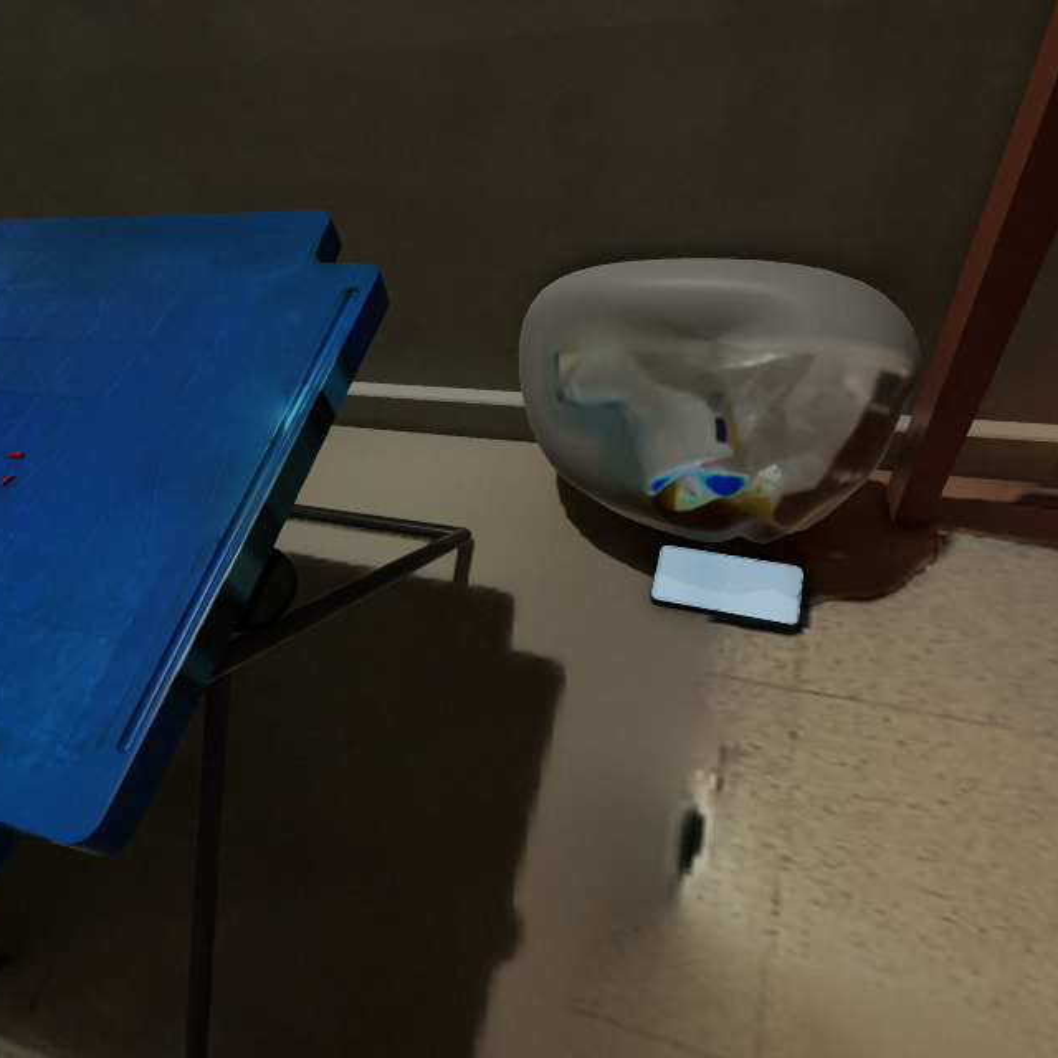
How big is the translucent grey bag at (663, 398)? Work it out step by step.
Physical size ≈ 36.1 cm
Edge pixels: (522, 394), (905, 405)
Size in the image = √((905 − 522)² + (405 − 394)²) = 383 px
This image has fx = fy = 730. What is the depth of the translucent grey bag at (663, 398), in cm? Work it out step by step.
Depth = focal length × physical size / size in the image = 730 × 36.1 / 383 = 68.8 cm
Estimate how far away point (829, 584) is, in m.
0.814
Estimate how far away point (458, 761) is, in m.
0.790
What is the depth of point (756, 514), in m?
0.732
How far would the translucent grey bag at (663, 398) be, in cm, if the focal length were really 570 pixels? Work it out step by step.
Depth = focal length × physical size / size in the image = 570 × 36.1 / 383 = 53.7 cm
